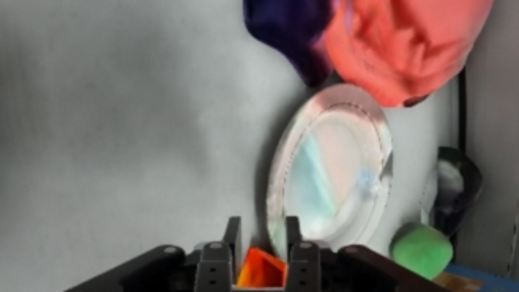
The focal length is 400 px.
closer object to fingertips the pink cloth seen at <415, 13> vs pixel <363, 122> ... pixel <363, 122>
hand lateral shift for the green toy seen at <410, 247> (mm; positive means left) ... -149
planar gripper move to pixel <453, 131> (mm; positive means left and up) ... [-247, 12]
vertical aim offset for the green toy seen at <410, 247>, gripper frame (mm; positive means up) ... -92
pixel <150, 62> fingertip range (mm) ... 109
gripper advance needed to reach the green toy seen at <410, 247> (mm) ... 174
gripper advance needed to reach pixel <453, 131> (mm) ... 300
